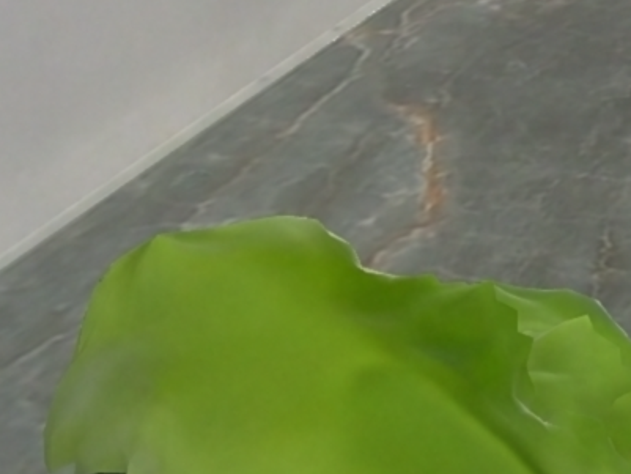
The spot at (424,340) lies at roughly 0.158 m from the camera.
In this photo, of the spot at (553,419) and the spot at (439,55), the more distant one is the spot at (439,55).
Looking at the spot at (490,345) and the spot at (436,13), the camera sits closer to the spot at (490,345).
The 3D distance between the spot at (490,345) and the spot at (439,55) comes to 0.344 m.
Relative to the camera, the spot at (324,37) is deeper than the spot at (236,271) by 0.406 m.
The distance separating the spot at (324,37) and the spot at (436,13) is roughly 0.056 m.
